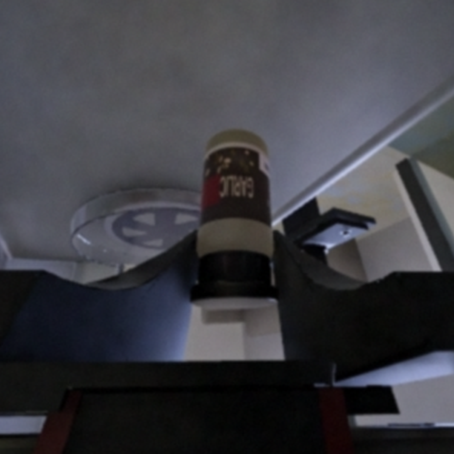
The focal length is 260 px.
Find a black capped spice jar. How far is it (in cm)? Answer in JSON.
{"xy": [226, 166], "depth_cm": 13.8}
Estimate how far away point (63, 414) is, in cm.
2.6
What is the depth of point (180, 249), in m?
0.108
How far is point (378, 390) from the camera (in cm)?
7.1
